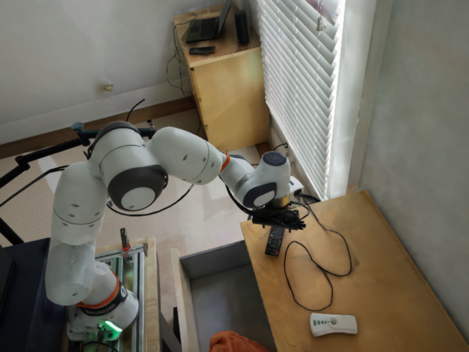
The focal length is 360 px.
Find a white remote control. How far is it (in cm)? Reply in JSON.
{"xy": [326, 323], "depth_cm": 103.2}
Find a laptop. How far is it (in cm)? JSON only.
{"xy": [206, 32], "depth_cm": 242.4}
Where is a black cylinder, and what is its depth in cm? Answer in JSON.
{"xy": [241, 15], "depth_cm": 215.4}
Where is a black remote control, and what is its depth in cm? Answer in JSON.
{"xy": [276, 233], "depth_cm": 127.1}
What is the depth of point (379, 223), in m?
1.277
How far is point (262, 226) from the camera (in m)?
1.271
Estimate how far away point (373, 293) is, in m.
1.111
